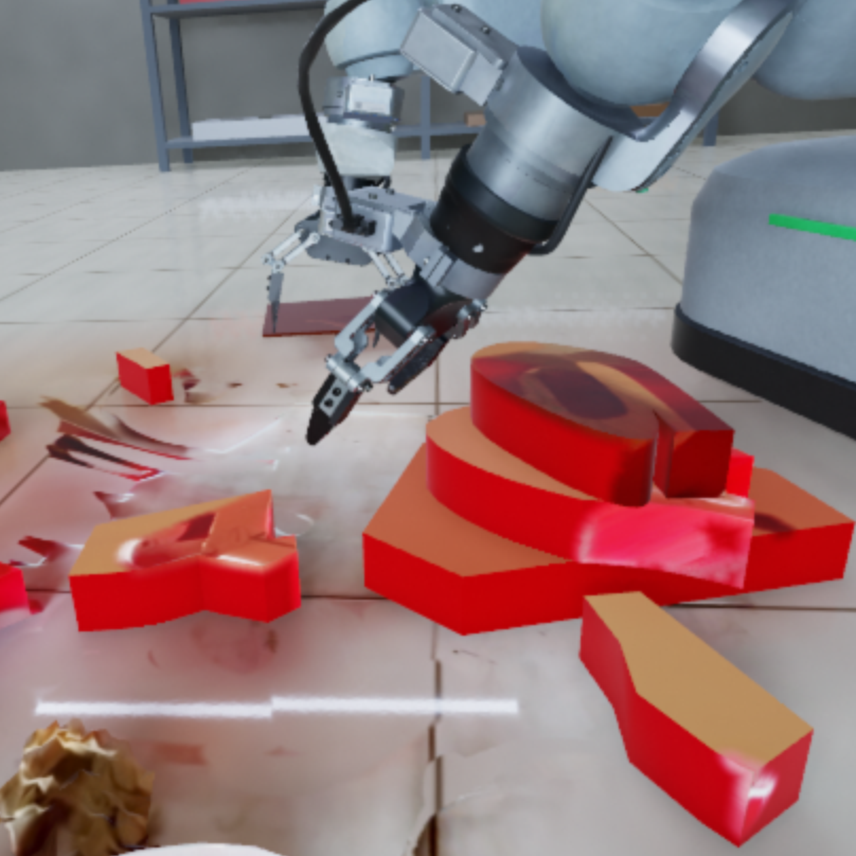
The red tan letter located at (x=155, y=573), length end to end? ~6.3 inches.
please estimate depth for the red tan letter located at (x=155, y=573) ~24.0 inches.
